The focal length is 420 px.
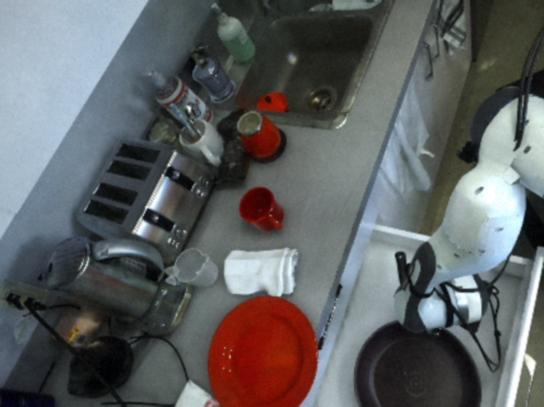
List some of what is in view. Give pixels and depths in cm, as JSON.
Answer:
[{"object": "white towel", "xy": [237, 263], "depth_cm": 99.9}, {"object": "red container", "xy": [266, 149], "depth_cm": 109.4}, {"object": "red plate", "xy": [251, 340], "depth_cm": 93.4}, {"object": "steel electric kettle", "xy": [73, 265], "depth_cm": 89.4}, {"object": "steel toaster", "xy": [167, 193], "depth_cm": 103.5}]

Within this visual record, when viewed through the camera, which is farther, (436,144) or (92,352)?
(436,144)

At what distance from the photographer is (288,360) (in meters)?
0.88

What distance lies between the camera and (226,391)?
89.4 cm

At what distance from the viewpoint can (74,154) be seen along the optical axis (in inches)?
42.73

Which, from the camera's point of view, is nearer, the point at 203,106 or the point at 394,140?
the point at 394,140

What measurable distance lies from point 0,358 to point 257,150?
0.80 metres

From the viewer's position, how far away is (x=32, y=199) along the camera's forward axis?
40.14 inches

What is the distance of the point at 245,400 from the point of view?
0.87m

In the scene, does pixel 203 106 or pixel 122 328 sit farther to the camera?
pixel 203 106

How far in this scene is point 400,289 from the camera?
83.7 centimetres

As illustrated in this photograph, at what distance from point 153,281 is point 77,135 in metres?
0.42

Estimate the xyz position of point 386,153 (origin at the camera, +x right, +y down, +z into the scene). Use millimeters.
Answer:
(311, -137, 1123)

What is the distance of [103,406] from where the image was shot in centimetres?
102.4

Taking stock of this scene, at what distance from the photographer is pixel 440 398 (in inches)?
41.48

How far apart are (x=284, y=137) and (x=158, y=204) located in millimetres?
373

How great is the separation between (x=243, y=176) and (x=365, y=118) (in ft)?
1.15

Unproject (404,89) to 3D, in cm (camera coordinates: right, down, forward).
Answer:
(34.6, -29.7, 107.8)
